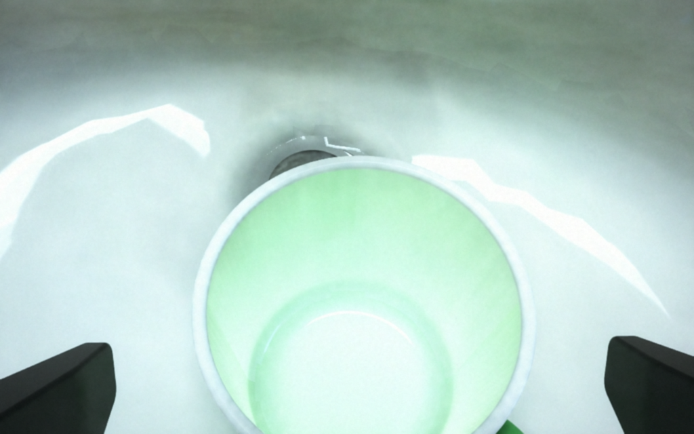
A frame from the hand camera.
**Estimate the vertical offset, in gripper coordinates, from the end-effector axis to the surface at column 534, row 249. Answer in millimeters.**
down by 20 mm

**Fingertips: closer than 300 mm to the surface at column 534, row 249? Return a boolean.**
true

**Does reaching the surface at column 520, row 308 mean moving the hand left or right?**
right

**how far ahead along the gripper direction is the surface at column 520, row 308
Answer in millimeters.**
30 mm

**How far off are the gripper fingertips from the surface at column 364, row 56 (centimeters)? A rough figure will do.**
17 cm

